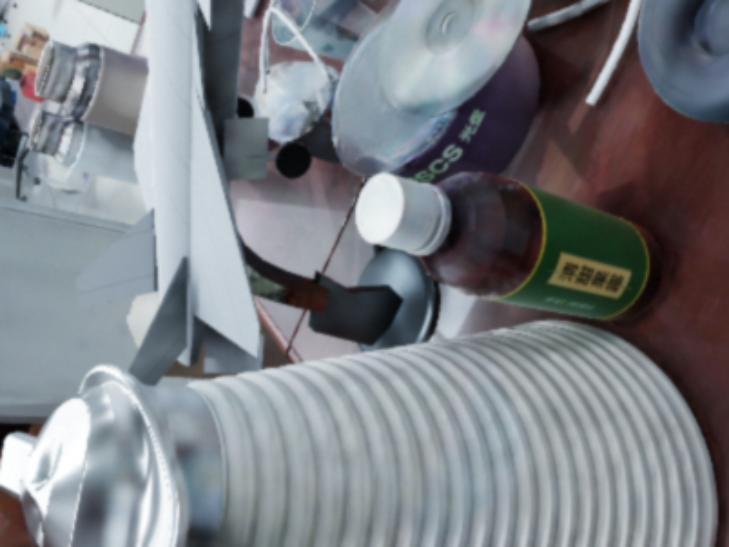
Determine whether the metallic flask at pixel (100, 95) is positioned at a distance of less than 100 centimeters from the camera. Return JSON.
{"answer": true}

How far is the brown bottle at pixel (588, 265) to the white ribbed kettle at pixel (430, 459)? Measure in cm. Return JSON.
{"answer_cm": 12}

Compute the depth of the white ribbed kettle at pixel (430, 459) in camera coordinates. Measure in cm. Return JSON.
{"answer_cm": 24}

